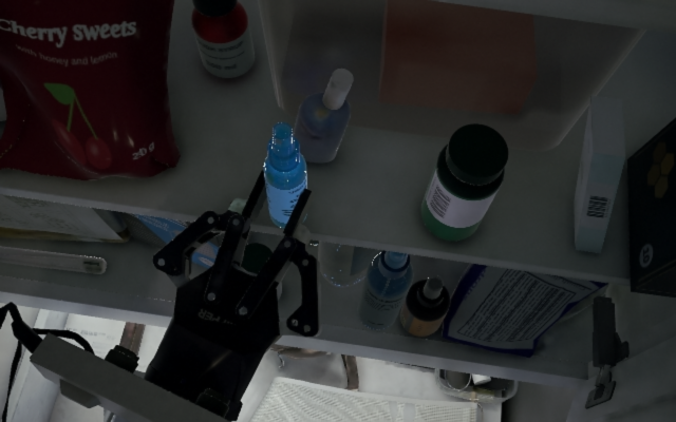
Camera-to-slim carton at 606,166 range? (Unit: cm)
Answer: 43.3 centimetres
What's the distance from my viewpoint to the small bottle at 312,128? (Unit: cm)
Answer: 51.2 centimetres
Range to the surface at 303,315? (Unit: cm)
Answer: 47.3 centimetres
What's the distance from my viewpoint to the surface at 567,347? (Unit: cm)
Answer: 76.2 centimetres
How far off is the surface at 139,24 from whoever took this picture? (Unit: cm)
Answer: 50.4 centimetres
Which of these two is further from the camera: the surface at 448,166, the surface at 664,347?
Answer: The surface at 664,347
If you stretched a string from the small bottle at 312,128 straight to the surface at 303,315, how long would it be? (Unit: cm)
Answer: 14.5 centimetres
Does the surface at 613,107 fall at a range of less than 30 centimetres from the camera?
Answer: No
